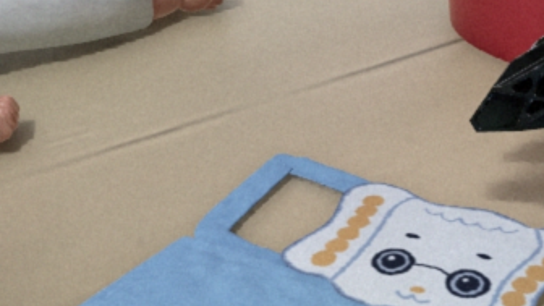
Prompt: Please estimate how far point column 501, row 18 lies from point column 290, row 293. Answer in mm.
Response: Close to 268 millimeters.

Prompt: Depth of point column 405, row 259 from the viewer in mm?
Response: The camera is 303 millimeters from point column 405, row 259.

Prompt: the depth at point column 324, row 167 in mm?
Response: 378 millimeters from the camera.

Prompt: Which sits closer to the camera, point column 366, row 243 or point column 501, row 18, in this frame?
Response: Going with point column 366, row 243.

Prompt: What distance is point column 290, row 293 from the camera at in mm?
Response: 290 millimeters.

